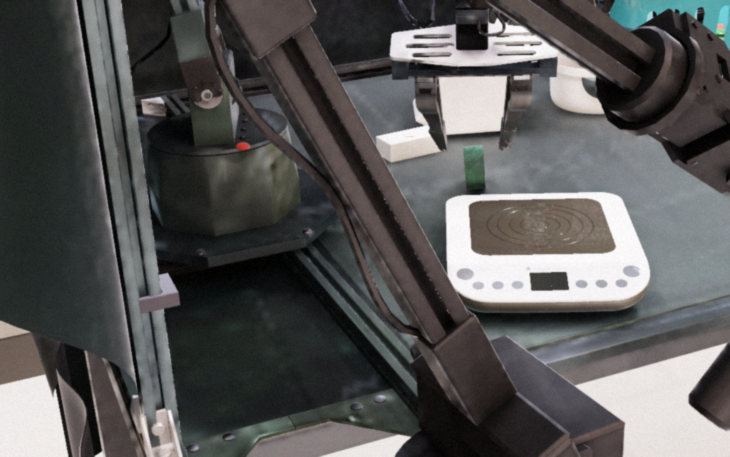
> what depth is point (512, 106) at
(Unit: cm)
97.9cm
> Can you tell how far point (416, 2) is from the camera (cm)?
146.2cm
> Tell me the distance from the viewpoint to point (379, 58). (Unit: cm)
146.4cm
